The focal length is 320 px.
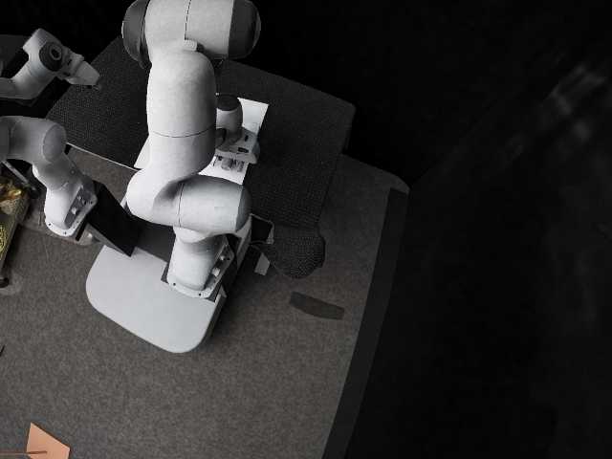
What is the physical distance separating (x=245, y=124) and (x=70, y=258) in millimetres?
1369

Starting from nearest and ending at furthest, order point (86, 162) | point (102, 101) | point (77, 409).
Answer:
point (102, 101) → point (77, 409) → point (86, 162)

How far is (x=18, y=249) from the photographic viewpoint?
4.711 feet

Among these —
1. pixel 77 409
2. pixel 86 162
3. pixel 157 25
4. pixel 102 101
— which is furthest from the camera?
pixel 86 162

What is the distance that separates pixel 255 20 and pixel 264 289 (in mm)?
1459

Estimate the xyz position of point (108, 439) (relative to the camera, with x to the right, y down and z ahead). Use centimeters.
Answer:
(-108.2, 115.0, 123.4)

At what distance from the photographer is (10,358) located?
3.990 ft

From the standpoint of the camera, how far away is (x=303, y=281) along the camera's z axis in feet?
5.758

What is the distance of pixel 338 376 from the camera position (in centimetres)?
161.5

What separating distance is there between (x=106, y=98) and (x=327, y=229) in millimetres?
1369

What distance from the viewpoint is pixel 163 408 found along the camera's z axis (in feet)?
4.508

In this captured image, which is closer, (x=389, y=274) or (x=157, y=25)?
(x=157, y=25)

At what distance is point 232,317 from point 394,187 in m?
1.326

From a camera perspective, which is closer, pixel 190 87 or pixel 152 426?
pixel 190 87

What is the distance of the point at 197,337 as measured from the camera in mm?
1281

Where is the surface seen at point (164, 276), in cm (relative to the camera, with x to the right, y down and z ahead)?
(-40.6, 13.6, 84.5)

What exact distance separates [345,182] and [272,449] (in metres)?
1.662

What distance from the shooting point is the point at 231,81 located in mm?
1148

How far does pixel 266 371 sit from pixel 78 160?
178.7 centimetres

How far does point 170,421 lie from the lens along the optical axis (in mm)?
1358

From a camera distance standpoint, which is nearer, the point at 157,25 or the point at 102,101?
the point at 157,25

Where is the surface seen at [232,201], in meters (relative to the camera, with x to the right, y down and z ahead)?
(-0.132, -0.051, 0.562)

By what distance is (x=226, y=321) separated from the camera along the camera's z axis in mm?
1601
